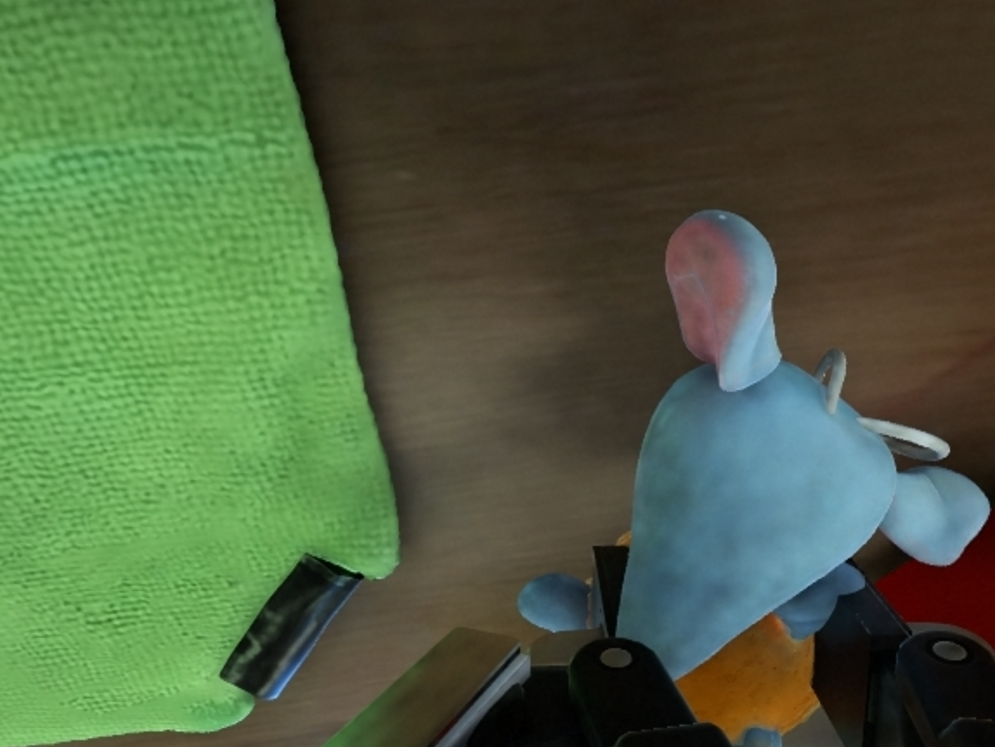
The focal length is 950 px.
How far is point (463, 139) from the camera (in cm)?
14.6
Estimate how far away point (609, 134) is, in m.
0.15
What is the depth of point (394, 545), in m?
0.19
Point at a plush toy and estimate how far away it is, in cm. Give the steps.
Pixel: (779, 467)
Opposite edges: (619, 612), (845, 402)
Apparent size = sqrt((845 - 619)**2 + (612 - 402)**2) = 309 px
Physical size ~ 4.4 cm
Distance = focal length * physical size / apparent size = 950 * 4.4 / 309 = 13.5 cm
